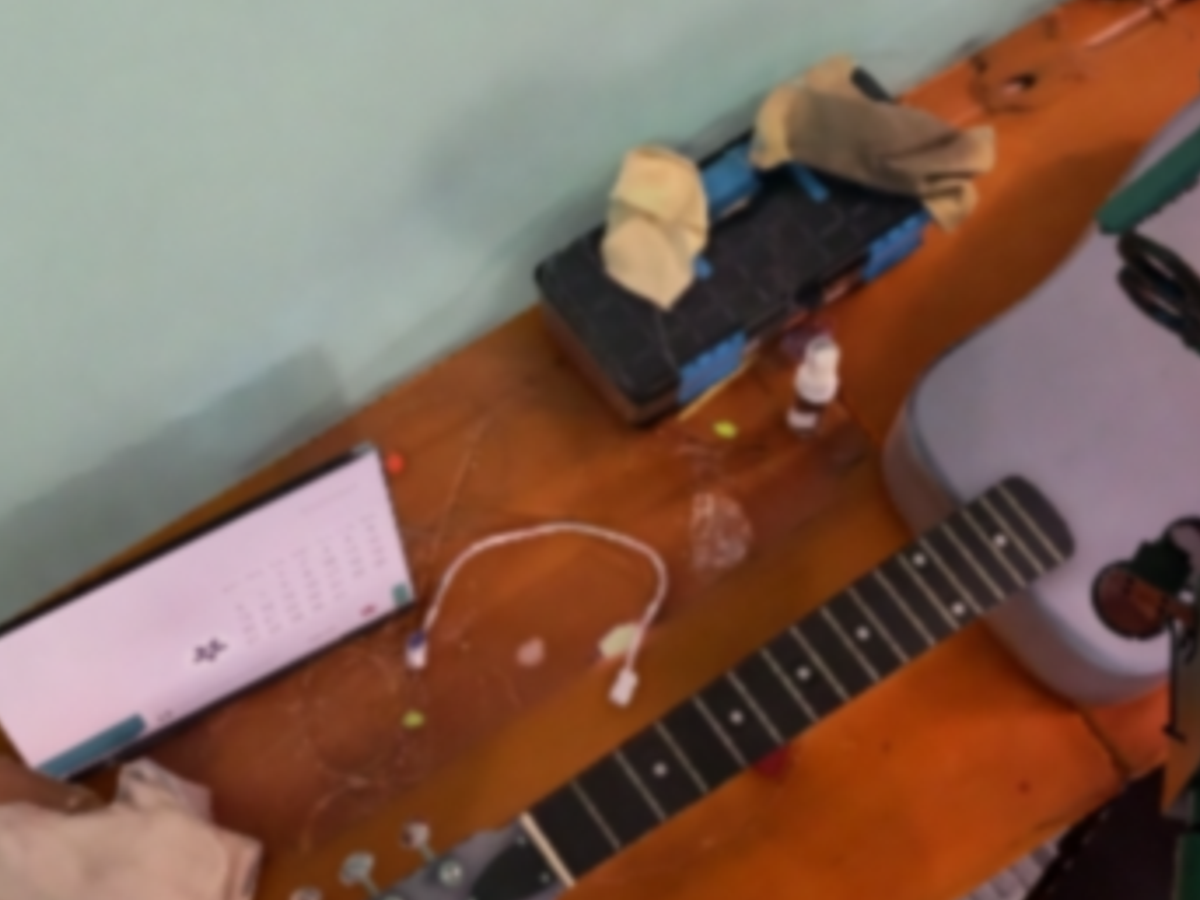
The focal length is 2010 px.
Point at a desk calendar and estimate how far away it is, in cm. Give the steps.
Location: (138, 621)
Endpoints: (0, 723), (398, 524)
Span in the image = √((398 − 0)² + (723 − 524)²) = 445 px
Physical span ≈ 25.6 cm
Distance = focal length × physical span / span in the image = 2010 × 25.6 / 445 = 115.6 cm
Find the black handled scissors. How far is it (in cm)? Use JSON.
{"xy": [1194, 316], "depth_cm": 93.1}
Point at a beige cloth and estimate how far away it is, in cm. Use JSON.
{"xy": [173, 891], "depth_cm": 114.6}
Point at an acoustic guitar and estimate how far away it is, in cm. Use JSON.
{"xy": [1054, 565], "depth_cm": 116.2}
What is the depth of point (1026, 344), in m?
1.222
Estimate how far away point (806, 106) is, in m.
1.261
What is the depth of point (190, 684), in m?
1.220
